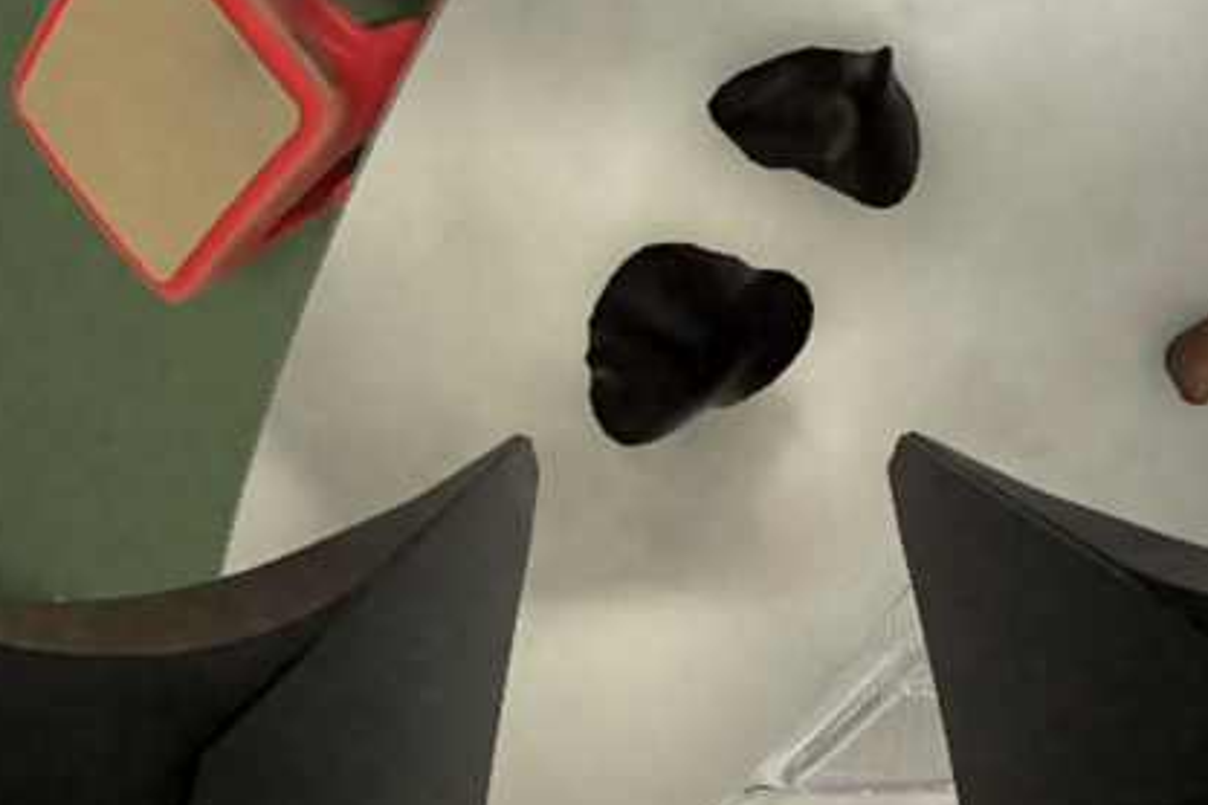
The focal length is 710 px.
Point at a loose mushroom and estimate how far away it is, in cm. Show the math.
Position in the image: (641, 325)
Endpoints: (591, 372), (793, 276)
Size in the image = sqrt((793 - 591)^2 + (372 - 276)^2) = 224 px
Actual size: about 4.5 cm
Depth = focal length * actual size / size in the image = 710 * 4.5 / 224 = 14.3 cm
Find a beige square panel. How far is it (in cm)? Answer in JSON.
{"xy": [140, 70], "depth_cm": 40.8}
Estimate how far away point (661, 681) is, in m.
0.216
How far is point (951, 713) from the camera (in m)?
0.088
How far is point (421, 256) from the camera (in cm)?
14.0
